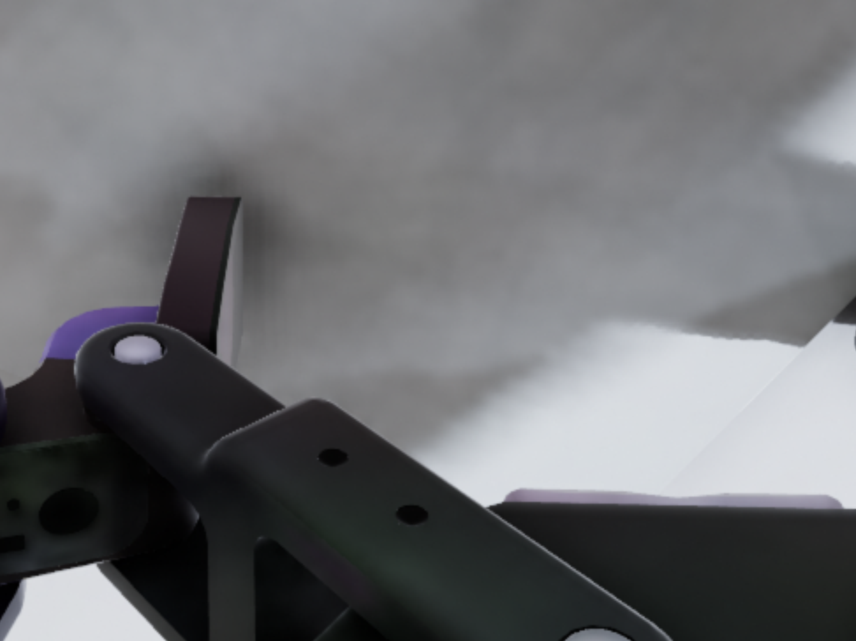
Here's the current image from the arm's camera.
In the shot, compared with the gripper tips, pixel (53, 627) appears lower.
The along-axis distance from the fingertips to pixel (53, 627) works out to 4 cm.
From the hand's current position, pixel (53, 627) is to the left.
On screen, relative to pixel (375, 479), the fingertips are higher.
